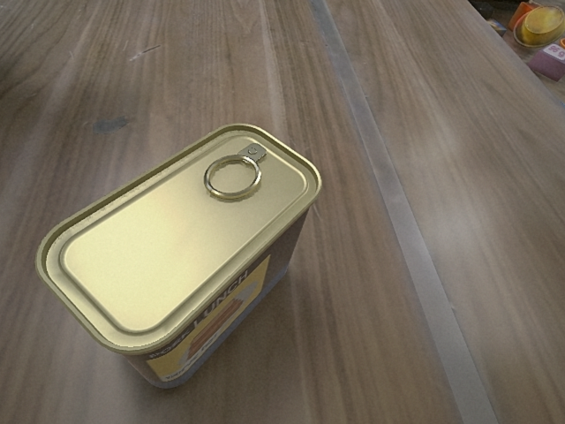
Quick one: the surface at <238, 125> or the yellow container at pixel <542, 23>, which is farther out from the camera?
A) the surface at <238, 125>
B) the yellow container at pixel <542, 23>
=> B
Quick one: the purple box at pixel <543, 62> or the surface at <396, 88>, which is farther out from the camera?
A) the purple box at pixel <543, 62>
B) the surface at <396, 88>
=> A
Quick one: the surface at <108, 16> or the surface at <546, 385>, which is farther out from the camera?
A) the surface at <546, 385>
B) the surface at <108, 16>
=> B
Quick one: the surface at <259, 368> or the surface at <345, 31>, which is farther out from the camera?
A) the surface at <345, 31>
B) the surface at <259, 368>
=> A
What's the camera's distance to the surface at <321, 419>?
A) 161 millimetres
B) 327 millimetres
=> A
